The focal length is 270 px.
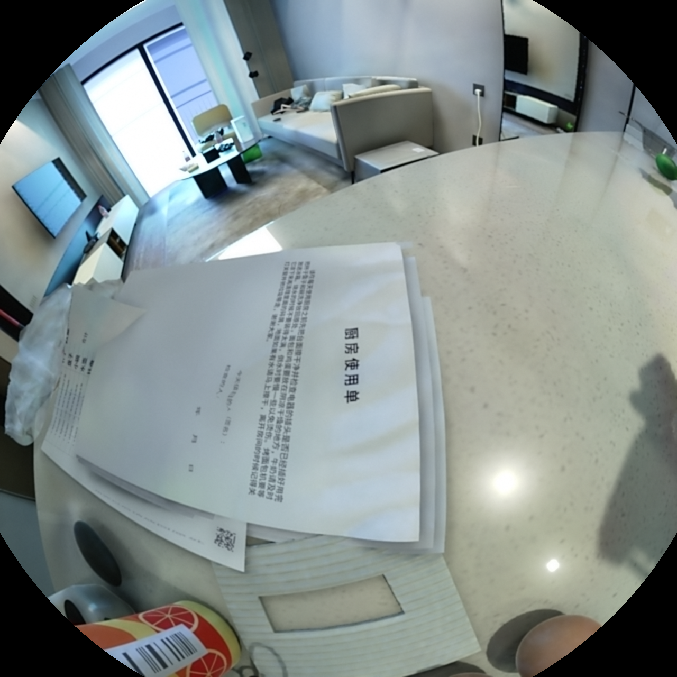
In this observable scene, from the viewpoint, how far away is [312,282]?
19.1 centimetres

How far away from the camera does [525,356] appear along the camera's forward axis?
0.445ft

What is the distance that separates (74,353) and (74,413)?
0.063 meters

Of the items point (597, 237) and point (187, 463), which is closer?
point (187, 463)

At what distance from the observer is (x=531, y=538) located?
0.085 metres

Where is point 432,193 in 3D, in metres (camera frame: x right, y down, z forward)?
(0.094, -0.145, 0.230)

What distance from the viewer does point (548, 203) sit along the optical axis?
201mm

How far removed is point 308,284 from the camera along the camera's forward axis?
191 mm

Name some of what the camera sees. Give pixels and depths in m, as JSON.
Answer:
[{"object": "printed paper sheet", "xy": [91, 326], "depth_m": 0.180}, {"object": "translucent plastic bag", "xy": [49, 315], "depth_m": 0.207}]

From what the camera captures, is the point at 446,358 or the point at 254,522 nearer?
the point at 254,522

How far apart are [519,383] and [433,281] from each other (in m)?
0.089

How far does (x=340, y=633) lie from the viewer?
0.076m

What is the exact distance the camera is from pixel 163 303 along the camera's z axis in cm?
19.9

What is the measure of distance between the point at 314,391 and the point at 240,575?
0.388ft

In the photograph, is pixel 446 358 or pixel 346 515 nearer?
pixel 346 515

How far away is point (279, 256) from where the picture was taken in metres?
0.209

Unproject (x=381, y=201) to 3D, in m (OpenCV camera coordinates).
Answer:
(0.041, -0.133, 0.235)

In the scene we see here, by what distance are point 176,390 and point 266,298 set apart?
0.092 meters
